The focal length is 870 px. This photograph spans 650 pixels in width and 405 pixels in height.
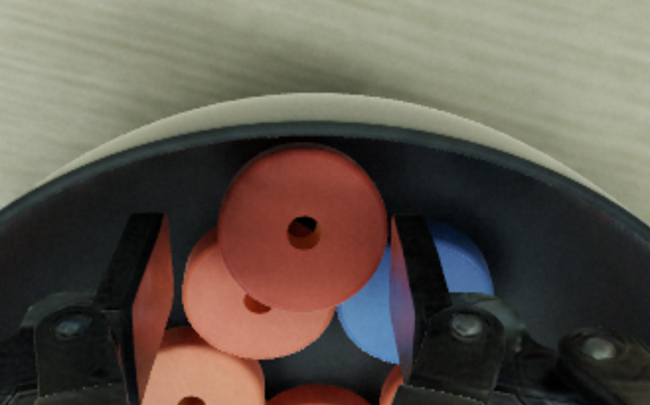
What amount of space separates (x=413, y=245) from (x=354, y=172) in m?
0.028

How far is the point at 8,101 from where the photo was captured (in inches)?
7.75

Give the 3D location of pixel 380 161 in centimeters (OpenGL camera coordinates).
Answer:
(1.3, 1.0, -19.7)

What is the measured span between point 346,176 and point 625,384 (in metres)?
0.078

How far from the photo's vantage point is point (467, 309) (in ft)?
0.456

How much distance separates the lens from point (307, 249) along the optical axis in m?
0.186

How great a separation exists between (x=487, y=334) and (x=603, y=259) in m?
0.066

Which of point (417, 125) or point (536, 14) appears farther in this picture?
point (536, 14)

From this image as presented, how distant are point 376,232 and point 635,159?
6.6 cm

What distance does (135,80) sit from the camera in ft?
0.638

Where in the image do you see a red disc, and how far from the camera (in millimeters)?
[291,281], 187 millimeters

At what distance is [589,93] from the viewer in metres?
0.196

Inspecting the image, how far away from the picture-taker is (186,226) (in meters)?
0.208

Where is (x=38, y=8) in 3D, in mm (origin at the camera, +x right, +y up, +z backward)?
(-63, 42, -187)

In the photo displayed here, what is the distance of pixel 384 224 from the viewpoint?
187 mm

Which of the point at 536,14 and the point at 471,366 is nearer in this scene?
the point at 471,366

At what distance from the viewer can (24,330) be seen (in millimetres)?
142

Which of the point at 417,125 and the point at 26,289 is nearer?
the point at 417,125
